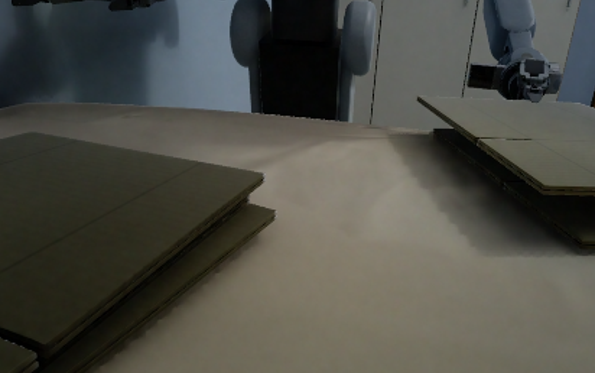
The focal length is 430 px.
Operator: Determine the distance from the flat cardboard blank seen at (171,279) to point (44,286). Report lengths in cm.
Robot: 5.8
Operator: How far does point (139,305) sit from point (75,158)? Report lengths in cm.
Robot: 15.1
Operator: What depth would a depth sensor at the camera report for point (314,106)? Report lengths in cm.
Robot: 84.2
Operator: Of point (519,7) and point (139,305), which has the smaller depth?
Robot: point (139,305)
